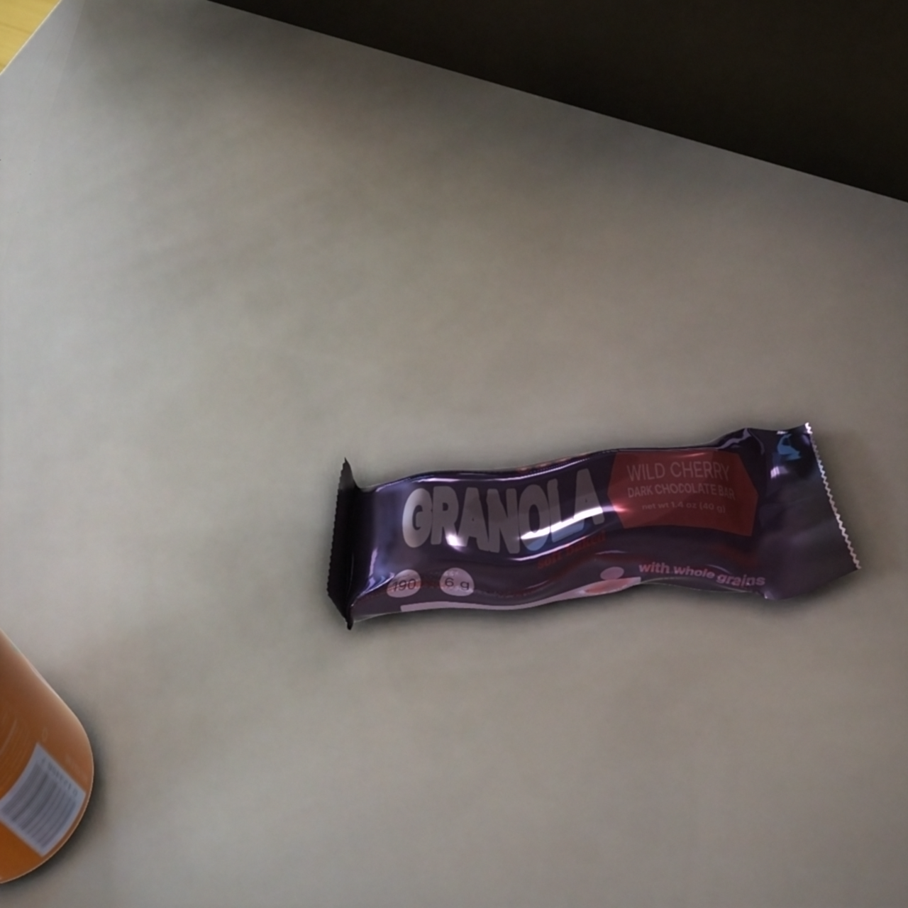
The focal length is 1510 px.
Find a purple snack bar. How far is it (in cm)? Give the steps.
Location: (751, 530)
Opposite edges: (332, 546), (836, 508)
Apparent size = sqrt((836 - 332)^2 + (546 - 508)^2) = 505 px
Physical size: about 14.4 cm
Distance = focal length * physical size / apparent size = 1510 * 14.4 / 505 = 43.1 cm
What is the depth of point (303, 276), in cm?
50.6
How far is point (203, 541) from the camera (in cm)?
45.7
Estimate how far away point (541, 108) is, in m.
0.534
